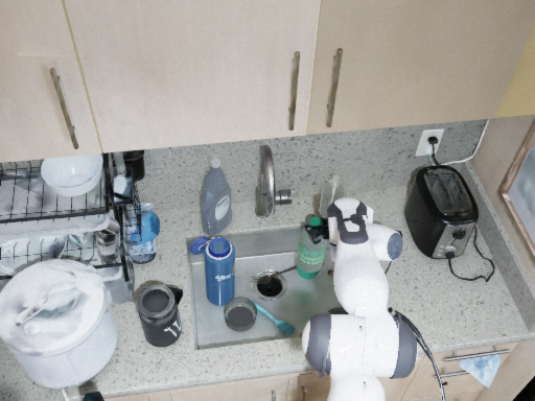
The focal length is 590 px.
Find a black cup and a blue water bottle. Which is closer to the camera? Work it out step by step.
Black cup: pixel (163, 327), depth ~ 154.9 cm
Blue water bottle: pixel (224, 289), depth ~ 181.7 cm
Depths: 154.9 < 181.7
Closer: black cup
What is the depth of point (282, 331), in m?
1.830
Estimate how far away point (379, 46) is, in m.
1.185
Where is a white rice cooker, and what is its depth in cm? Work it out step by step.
Pixel: (45, 332)
Edges: (59, 258), (59, 388)
Size in the image = 388 - 258 = 130 px
Real size ~ 33.2 cm
Depth = focal length * real size / size in the image = 590 * 33.2 / 130 = 150.7 cm
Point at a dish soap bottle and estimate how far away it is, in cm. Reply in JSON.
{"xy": [213, 217], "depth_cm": 181.9}
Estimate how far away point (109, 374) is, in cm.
157.8
